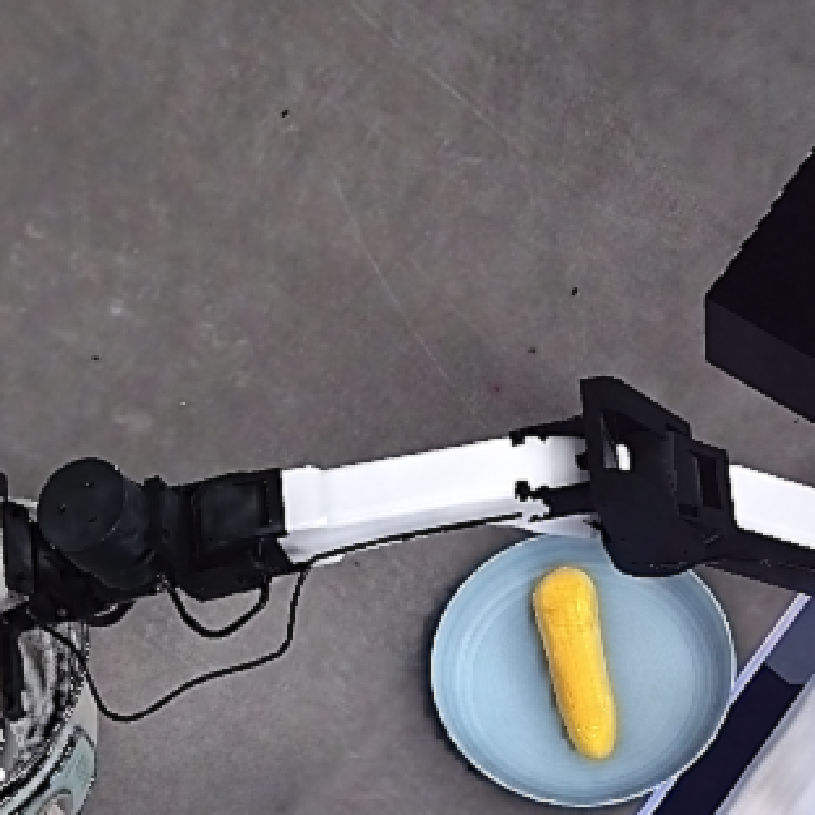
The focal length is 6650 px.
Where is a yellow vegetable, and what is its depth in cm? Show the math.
Location: (555, 607)
Edges: (558, 569), (596, 759)
Size in pixels = sqrt((596 - 558)^2 + (759 - 569)^2) = 194 px
Actual size: about 13.1 cm
Distance = focal length * actual size / size in pixels = 6650 * 13.1 / 194 = 449.0 cm
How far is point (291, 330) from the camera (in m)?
4.475
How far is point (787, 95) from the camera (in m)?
4.499
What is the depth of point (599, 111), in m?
4.511
